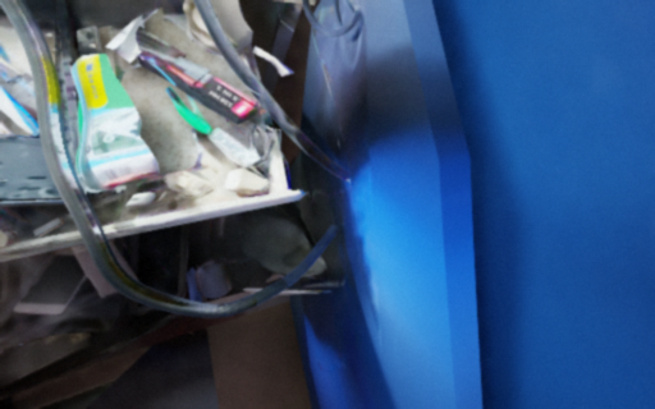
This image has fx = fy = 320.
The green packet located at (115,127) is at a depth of 0.226 metres.
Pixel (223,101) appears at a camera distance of 0.279 metres.
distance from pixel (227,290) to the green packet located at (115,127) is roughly 0.393 metres
